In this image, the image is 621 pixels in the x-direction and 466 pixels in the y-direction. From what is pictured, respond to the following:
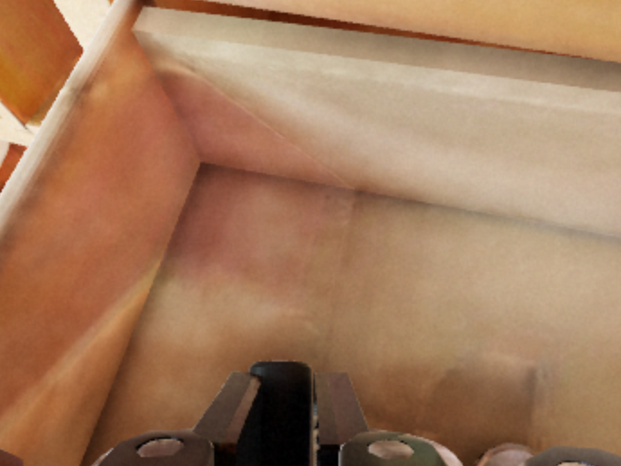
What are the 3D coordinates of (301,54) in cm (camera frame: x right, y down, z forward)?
(-0.2, -4.0, 9.7)

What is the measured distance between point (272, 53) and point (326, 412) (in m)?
0.08

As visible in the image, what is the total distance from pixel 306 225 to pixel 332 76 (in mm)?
53

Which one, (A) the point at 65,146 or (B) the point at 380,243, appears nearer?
(A) the point at 65,146

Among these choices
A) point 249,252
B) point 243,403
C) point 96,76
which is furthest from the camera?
point 249,252

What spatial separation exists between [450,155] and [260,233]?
0.205 feet

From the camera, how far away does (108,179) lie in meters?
0.10

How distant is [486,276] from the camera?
13.0cm

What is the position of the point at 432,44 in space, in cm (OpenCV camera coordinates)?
(2.6, -4.1, 9.4)

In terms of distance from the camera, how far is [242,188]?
14.8cm

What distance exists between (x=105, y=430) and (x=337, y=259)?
0.265ft

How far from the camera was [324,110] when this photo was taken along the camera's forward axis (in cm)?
11.2

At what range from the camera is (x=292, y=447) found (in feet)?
0.28

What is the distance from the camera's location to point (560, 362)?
11.9 centimetres

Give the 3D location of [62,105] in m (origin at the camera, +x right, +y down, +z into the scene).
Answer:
(-0.052, -0.027, 0.092)

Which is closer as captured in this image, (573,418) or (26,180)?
(26,180)

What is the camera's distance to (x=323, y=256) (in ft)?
0.45

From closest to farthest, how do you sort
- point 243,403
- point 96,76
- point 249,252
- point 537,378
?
point 243,403 < point 96,76 < point 537,378 < point 249,252

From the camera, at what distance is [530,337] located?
0.12 m

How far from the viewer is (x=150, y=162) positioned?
0.400ft

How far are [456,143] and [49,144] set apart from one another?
3.65 inches

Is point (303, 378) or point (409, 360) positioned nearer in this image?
point (303, 378)

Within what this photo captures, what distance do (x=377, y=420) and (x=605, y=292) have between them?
2.95 inches
